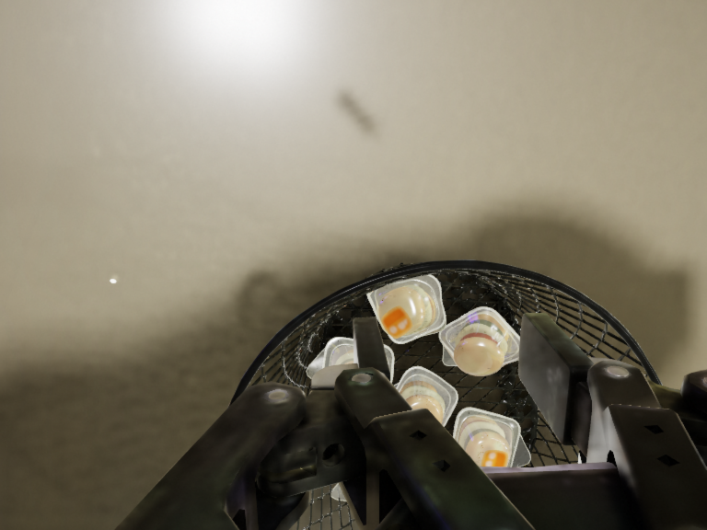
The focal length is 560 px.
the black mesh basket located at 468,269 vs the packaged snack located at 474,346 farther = The packaged snack
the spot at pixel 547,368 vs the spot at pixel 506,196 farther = The spot at pixel 506,196
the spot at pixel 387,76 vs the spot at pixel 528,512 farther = The spot at pixel 387,76
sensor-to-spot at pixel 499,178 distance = 292 millimeters
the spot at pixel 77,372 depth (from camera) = 311 millimeters
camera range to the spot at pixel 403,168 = 290 millimeters
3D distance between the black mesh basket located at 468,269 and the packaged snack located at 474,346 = 97 millimeters
